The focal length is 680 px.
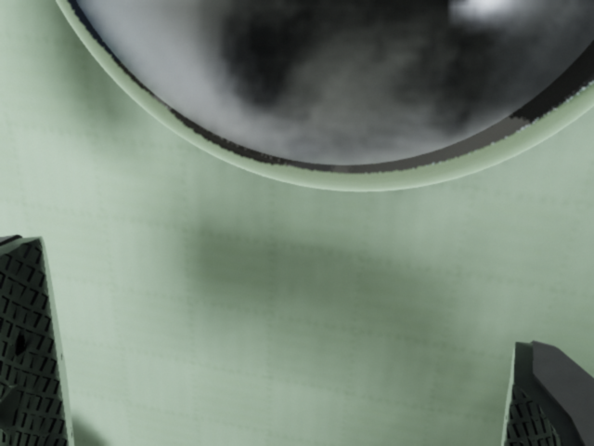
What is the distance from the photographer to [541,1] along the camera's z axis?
0.277 feet

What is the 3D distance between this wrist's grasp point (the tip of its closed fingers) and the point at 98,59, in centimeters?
5.9

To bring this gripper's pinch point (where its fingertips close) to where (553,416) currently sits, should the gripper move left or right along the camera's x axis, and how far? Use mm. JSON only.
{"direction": "right", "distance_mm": 32}

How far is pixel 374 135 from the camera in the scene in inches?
3.93

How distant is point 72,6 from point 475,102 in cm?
6.2

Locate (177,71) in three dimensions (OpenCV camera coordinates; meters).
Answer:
(-0.018, -0.022, 0.101)

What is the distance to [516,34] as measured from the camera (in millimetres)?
87

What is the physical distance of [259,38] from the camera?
0.304 feet

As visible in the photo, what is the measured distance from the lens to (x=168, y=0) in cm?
9.4

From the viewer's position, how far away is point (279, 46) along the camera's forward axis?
9.3cm

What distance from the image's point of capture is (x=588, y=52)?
9.0 centimetres

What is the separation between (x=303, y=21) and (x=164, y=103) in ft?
0.10

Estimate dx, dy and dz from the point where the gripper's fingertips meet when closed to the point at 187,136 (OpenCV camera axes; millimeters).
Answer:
(-17, -38, 3)

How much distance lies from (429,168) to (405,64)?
0.02 meters

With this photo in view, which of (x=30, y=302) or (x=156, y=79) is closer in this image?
(x=30, y=302)

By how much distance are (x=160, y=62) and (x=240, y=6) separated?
17 millimetres

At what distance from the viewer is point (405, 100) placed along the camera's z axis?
9.5 centimetres

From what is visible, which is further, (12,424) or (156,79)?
(156,79)

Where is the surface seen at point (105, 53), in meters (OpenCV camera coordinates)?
(-0.030, -0.027, 0.107)

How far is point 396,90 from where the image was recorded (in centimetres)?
9.4

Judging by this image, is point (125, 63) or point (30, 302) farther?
point (125, 63)

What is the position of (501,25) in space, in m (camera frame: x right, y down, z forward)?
(0.026, -0.025, 0.086)

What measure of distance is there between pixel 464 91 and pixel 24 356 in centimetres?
6.5
